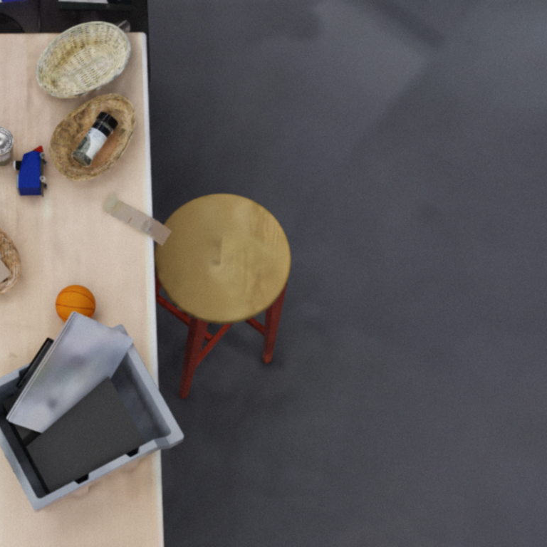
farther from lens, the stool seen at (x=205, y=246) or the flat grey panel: The stool.
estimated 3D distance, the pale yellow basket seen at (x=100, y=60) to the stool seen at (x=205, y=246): 0.5 m.
